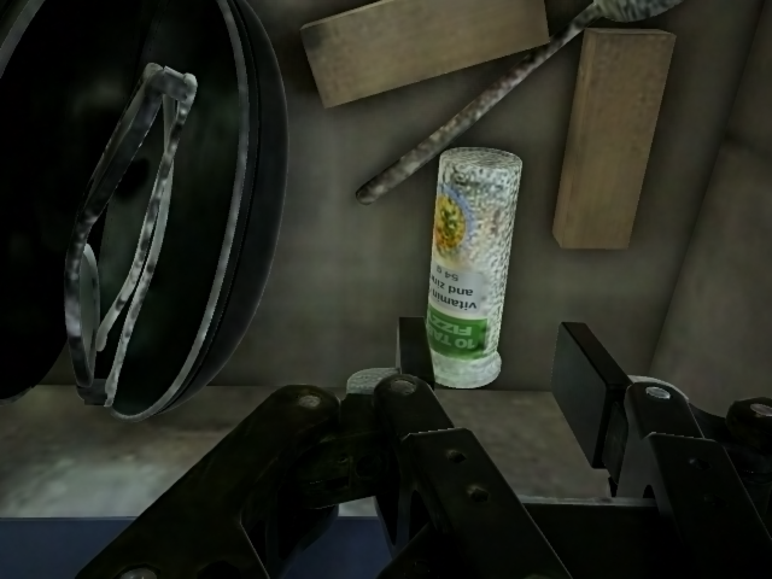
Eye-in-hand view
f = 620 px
planar end effector move to the teaspoon near column 613, row 9 - right by 47 millimetres / up by 91 millimetres
TCP lateral offset to the glasses near column 182, row 87 - left by 85 millimetres
lateral correction for the block near column 603, row 93 - right
TCP centering move for the surface at column 554, row 87 - right by 33 millimetres / up by 66 millimetres
the surface at column 343, row 187 gripper-relative location - left by 43 millimetres / up by 30 millimetres / forward by 79 millimetres
the small white cylinder near column 466, row 272 distance along gripper axis - 52 millimetres
viewer distance to the block near column 603, row 93 - 204 millimetres
lateral correction for the surface at column 451, row 286 - left by 3 millimetres
